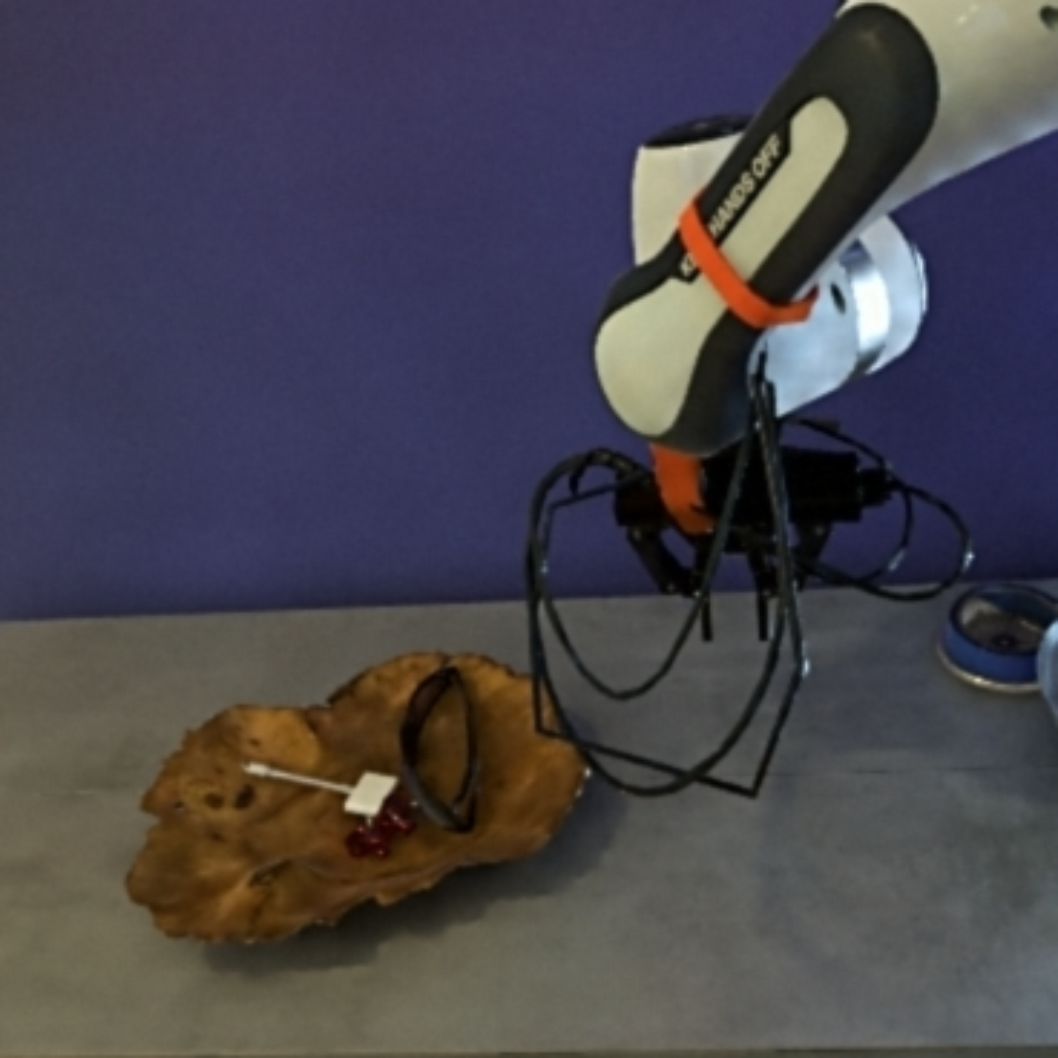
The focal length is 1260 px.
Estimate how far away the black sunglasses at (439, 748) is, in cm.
93.7
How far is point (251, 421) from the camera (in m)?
1.042
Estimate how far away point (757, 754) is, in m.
0.937
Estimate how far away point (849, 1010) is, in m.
0.754
